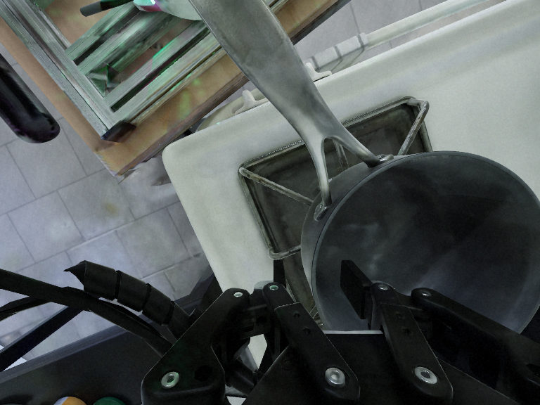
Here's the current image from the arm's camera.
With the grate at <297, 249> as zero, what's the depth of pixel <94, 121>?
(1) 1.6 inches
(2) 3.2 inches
(2) 3.2 inches
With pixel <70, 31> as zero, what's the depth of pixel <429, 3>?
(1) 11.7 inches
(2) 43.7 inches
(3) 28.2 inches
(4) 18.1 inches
(3) 28.2 inches
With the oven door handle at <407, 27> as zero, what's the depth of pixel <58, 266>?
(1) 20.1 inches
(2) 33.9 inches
(2) 33.9 inches
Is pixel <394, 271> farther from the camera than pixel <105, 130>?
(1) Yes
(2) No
(2) No
